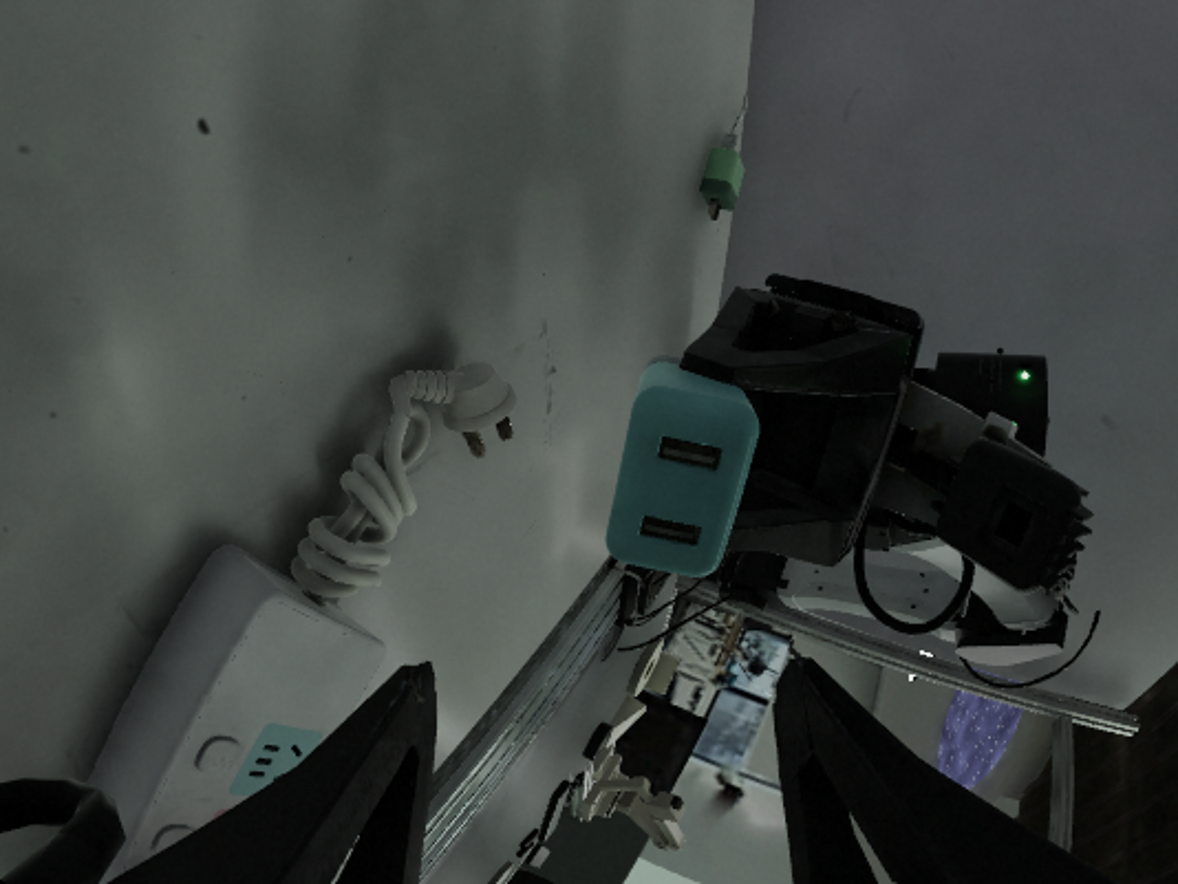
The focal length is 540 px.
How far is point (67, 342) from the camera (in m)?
0.085
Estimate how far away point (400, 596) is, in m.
0.239
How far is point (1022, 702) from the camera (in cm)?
63.2
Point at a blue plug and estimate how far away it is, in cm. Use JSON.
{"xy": [691, 499], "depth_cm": 10.9}
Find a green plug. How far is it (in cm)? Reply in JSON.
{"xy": [718, 170], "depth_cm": 41.8}
